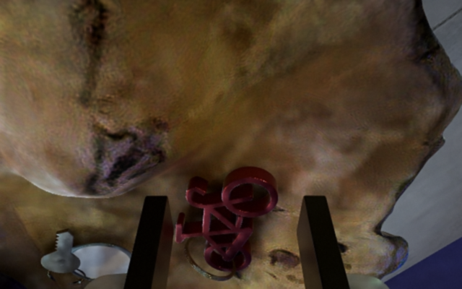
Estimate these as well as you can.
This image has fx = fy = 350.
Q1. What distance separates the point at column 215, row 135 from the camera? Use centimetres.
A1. roughly 10.9 centimetres

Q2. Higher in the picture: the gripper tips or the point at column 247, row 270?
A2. the gripper tips

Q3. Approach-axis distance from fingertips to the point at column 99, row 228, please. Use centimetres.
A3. roughly 0.6 centimetres

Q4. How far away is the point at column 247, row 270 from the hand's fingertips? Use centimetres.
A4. roughly 5.7 centimetres

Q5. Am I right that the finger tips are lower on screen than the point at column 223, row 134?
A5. yes

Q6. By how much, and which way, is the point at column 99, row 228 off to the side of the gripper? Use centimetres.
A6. 5.5 centimetres to the left

